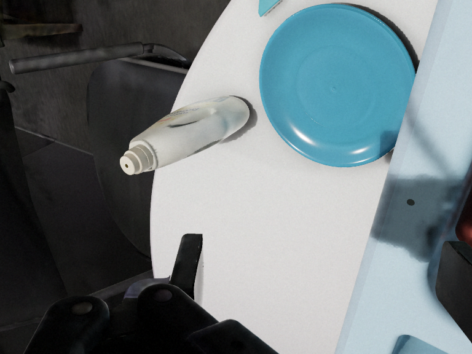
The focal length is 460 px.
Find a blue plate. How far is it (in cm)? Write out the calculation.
Pixel: (306, 73)
Opposite edges: (311, 160), (356, 7)
Size in pixels = √((356 - 311)² + (160 - 7)²) = 159 px
Real size ≈ 9.9 cm
Depth = focal length · real size / size in pixels = 460 · 9.9 / 159 = 28.6 cm
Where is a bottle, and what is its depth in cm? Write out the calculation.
Pixel: (224, 121)
Opposite edges: (119, 162), (246, 104)
Size in pixels = √((246 - 119)² + (162 - 104)²) = 140 px
Real size ≈ 9.6 cm
Depth = focal length · real size / size in pixels = 460 · 9.6 / 140 = 31.5 cm
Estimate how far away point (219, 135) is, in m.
0.296
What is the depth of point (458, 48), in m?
0.142
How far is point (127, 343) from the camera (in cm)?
10.7
